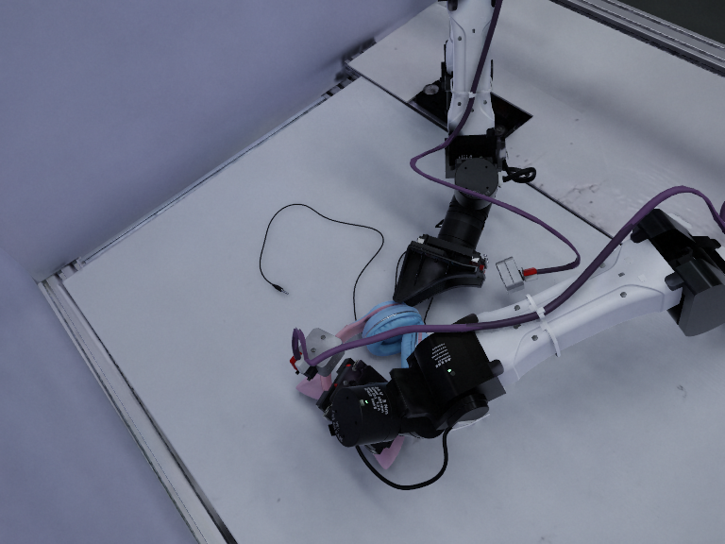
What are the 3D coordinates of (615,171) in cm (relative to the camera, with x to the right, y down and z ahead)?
(42.8, -17.0, 97.1)

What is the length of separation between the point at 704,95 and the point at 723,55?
123 mm

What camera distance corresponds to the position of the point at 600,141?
101.1 cm

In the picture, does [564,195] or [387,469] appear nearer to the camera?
[387,469]

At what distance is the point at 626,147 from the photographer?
996 millimetres

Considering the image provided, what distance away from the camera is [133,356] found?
0.90m

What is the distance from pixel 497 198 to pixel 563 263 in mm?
162

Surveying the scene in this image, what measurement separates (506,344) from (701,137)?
0.71 meters

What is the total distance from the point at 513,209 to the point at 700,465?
0.39 metres

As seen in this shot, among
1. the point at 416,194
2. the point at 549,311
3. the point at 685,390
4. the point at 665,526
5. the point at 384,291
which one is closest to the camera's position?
the point at 549,311

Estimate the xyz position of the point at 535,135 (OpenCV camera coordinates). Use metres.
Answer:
(0.314, -0.247, 1.038)

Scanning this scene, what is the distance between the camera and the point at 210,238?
3.311 ft

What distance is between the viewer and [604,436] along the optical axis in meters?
0.74

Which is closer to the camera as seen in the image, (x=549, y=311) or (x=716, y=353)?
(x=549, y=311)

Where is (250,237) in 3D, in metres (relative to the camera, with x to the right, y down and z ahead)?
(-0.195, -0.060, 0.999)

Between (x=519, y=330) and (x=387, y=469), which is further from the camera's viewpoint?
(x=387, y=469)

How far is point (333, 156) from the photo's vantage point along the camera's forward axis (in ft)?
3.54

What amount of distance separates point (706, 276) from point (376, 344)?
1.387 ft

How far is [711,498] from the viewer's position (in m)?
0.69

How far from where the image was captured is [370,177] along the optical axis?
1039 mm

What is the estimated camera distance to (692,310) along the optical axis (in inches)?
20.02

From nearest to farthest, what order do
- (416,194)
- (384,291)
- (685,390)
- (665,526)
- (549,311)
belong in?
(549,311), (665,526), (685,390), (384,291), (416,194)

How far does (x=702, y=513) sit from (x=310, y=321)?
22.46 inches
